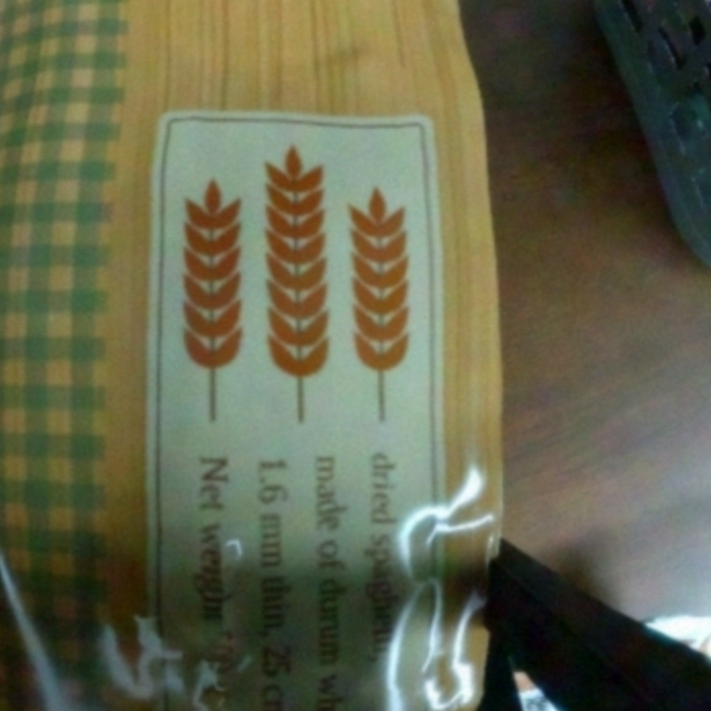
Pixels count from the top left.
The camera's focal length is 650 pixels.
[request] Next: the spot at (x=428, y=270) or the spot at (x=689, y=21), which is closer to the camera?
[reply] spot at (x=428, y=270)
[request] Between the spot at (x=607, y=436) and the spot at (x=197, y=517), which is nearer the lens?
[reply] spot at (x=197, y=517)
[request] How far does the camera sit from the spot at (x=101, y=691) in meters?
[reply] 0.070
